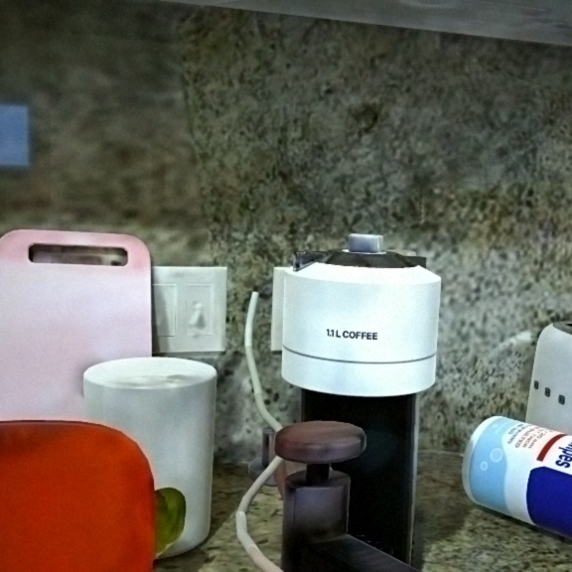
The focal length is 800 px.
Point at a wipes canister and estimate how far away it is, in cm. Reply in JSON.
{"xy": [562, 497], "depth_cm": 84.0}
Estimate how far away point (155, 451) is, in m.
0.774
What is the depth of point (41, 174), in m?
0.963
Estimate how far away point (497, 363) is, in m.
1.193
